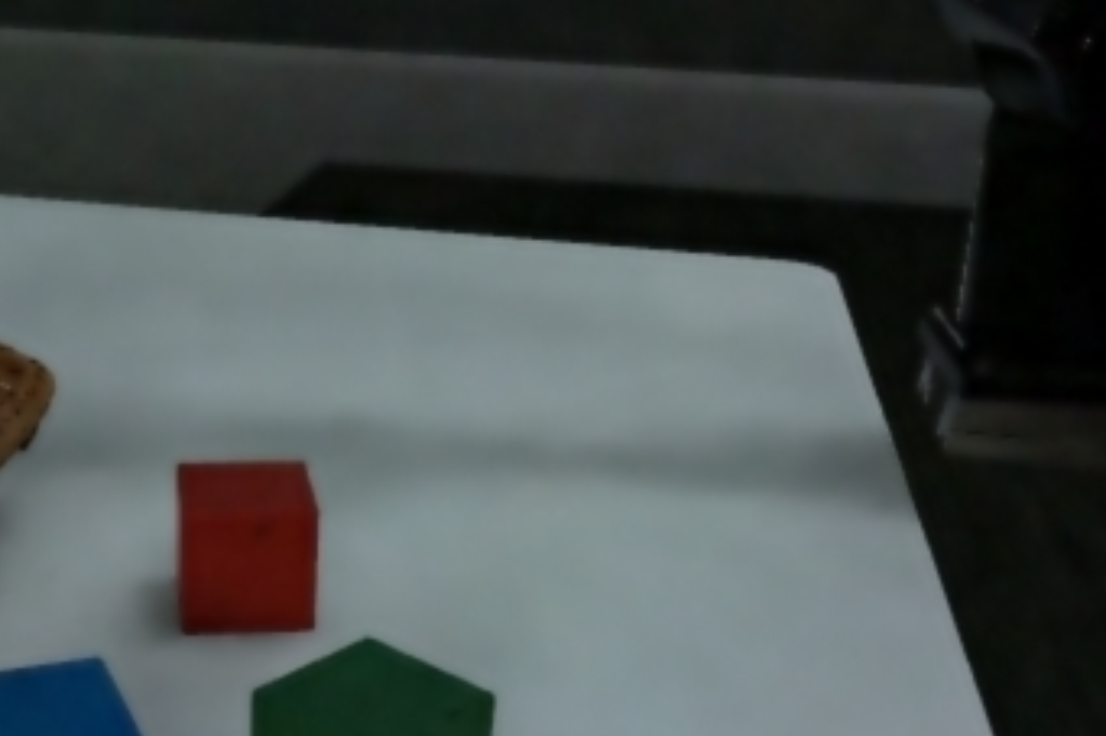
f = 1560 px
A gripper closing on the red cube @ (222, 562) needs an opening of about 5.1 centimetres.
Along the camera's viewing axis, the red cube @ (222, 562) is 56.1 centimetres out.
